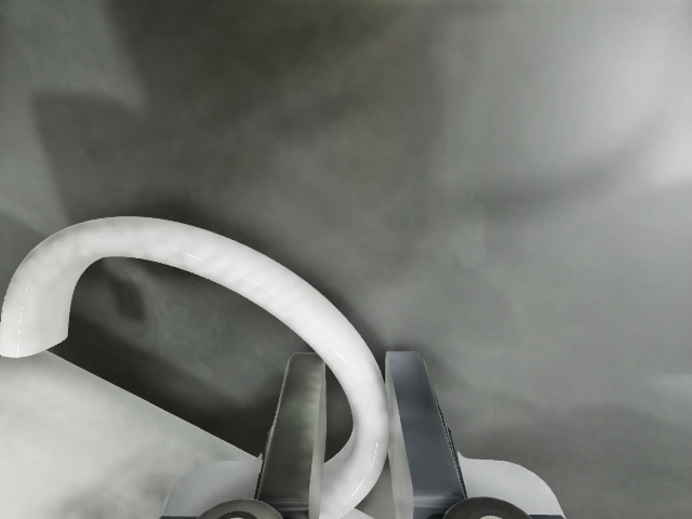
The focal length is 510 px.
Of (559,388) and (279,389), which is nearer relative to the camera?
(559,388)

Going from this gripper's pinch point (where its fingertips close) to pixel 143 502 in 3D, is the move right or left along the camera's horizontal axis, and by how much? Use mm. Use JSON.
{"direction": "left", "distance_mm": 37}

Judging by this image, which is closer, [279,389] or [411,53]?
[411,53]

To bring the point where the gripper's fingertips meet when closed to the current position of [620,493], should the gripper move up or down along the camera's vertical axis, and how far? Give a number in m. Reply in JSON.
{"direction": "down", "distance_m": 0.022}

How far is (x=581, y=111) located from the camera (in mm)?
74

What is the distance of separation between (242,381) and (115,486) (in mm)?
41

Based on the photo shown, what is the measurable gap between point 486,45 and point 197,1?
46mm

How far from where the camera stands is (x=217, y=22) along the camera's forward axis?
8.4cm

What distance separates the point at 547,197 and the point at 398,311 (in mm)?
36

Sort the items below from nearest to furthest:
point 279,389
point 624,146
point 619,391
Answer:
point 624,146, point 619,391, point 279,389

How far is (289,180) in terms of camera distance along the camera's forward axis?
0.094 metres

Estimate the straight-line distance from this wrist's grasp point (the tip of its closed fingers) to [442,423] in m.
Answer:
0.027

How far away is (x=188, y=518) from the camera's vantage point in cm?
6.5

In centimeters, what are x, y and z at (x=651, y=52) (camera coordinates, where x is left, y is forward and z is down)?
(-4.1, 6.8, -2.8)

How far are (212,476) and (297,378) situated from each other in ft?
0.073

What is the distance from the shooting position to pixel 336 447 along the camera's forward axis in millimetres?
128

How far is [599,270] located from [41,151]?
0.112 metres

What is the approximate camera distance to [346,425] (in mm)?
123

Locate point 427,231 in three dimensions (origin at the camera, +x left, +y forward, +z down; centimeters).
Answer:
(-1.4, 9.1, -0.5)

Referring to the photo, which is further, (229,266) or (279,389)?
(279,389)

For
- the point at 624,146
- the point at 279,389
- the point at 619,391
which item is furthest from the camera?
the point at 279,389

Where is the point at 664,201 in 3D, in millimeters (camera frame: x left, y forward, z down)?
(-48, 77, -9)

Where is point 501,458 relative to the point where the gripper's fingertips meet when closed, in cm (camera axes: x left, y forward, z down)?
(-3.2, 1.1, 1.7)

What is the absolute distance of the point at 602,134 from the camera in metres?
0.075

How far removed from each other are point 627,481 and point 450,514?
6.8 cm

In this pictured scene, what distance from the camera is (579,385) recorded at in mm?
98

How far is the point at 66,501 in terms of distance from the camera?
0.277 ft
